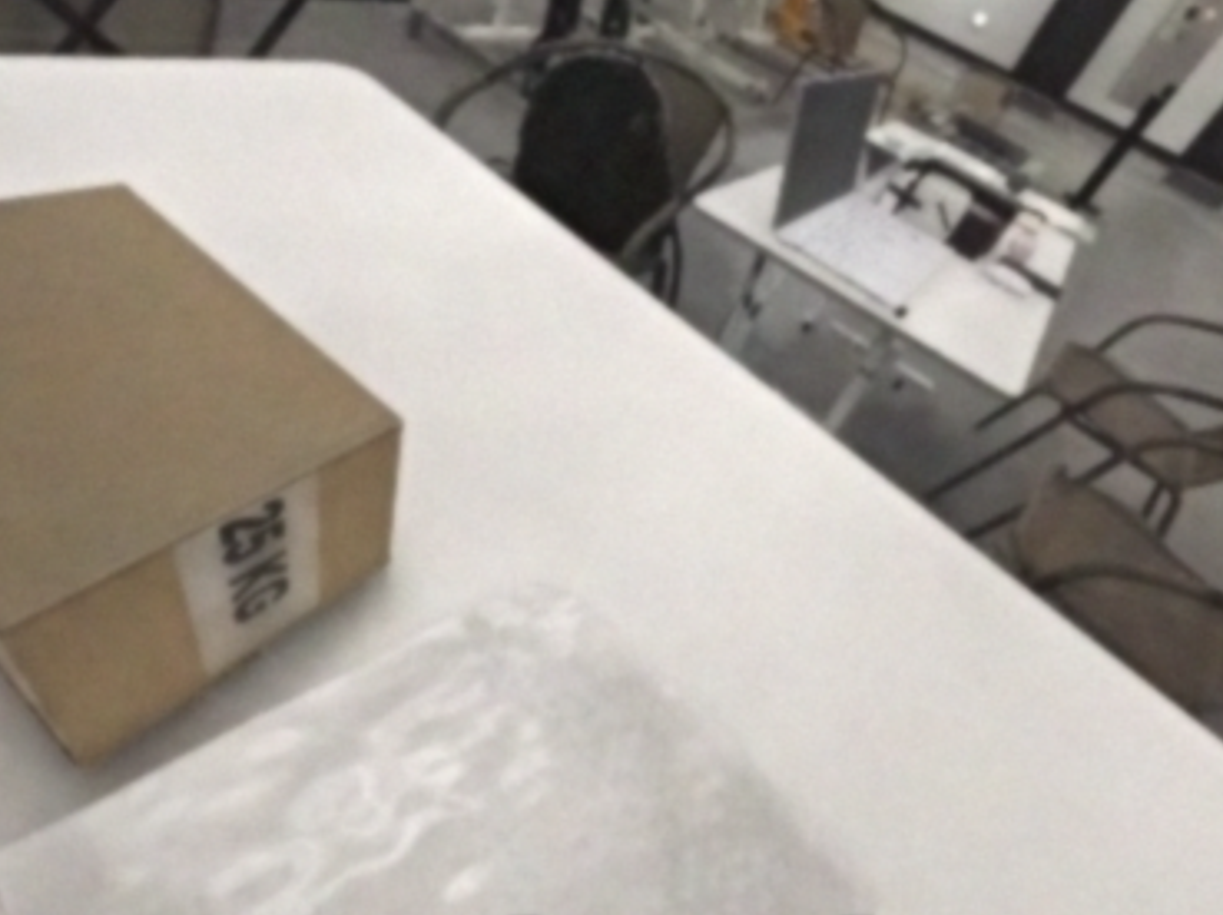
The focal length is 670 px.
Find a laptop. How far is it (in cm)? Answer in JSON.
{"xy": [826, 217], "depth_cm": 121.2}
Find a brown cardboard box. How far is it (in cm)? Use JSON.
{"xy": [190, 528], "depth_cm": 22.8}
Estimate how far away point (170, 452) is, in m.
0.246
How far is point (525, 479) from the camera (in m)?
0.438
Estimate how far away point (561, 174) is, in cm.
134.0
